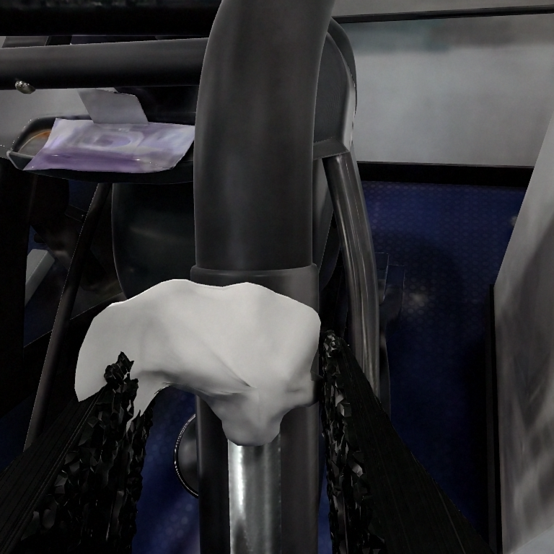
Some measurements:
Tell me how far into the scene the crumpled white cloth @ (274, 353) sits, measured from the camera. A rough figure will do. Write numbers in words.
ten centimetres

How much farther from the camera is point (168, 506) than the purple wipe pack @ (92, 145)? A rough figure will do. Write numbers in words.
sixty-eight centimetres

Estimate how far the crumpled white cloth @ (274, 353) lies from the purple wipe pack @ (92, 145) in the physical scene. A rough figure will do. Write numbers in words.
sixty-one centimetres

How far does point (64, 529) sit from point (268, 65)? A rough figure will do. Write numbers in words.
twelve centimetres

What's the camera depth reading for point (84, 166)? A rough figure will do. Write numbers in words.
sixty-one centimetres

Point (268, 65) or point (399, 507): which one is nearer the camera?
point (399, 507)

